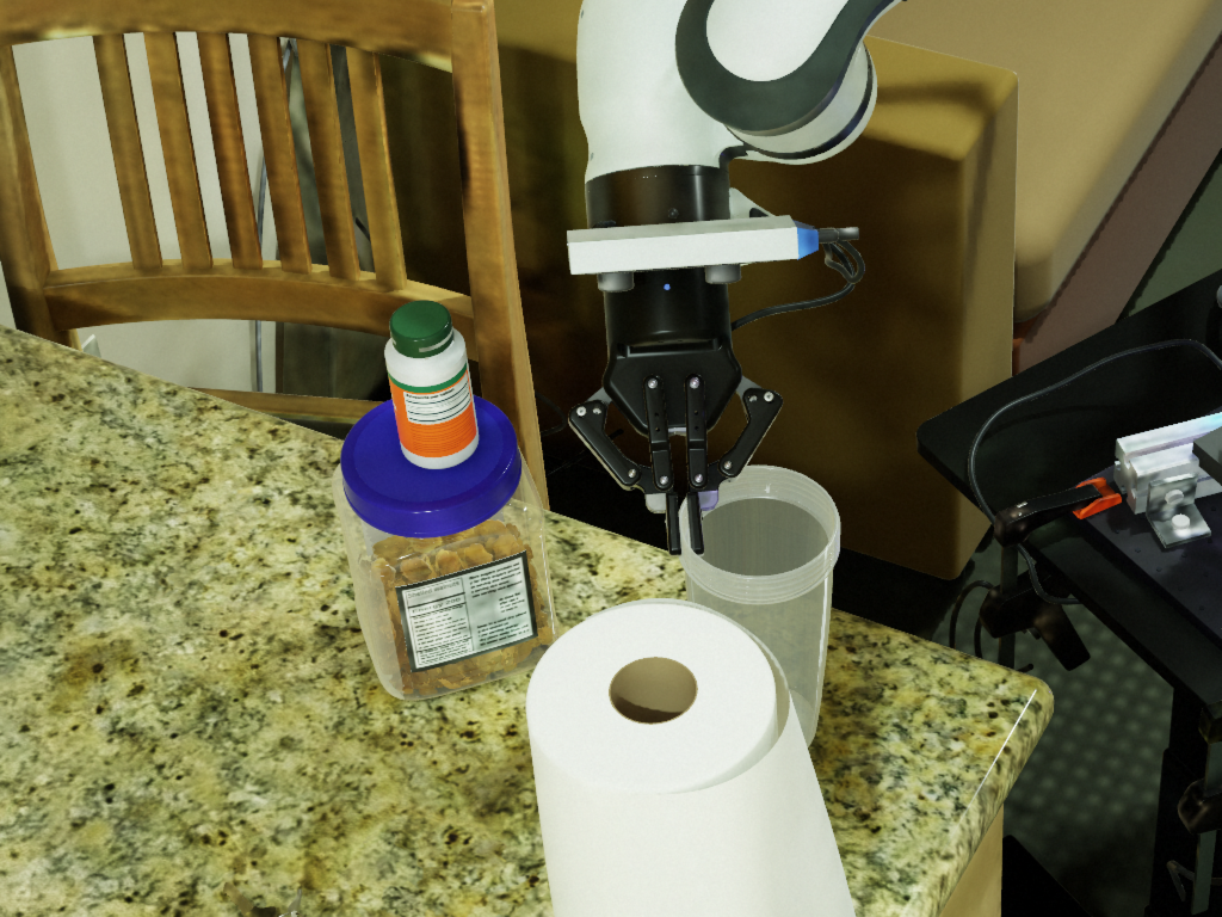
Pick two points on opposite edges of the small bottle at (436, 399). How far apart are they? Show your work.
True span ~ 5.0 cm
Endpoints: (393, 407), (472, 394)
Span in pixels = sqrt((472 - 393)**2 + (407 - 394)**2) = 80 px
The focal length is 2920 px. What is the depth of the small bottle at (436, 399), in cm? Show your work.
Depth = focal length * true span / span in pixels = 2920 * 5.0 / 80 = 182.5 cm
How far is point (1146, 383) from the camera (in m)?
2.436
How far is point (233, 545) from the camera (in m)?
2.061
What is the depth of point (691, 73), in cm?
166.3
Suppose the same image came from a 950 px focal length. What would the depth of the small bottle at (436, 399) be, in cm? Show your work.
Depth = focal length * true span / span in pixels = 950 * 5.0 / 80 = 59.4 cm
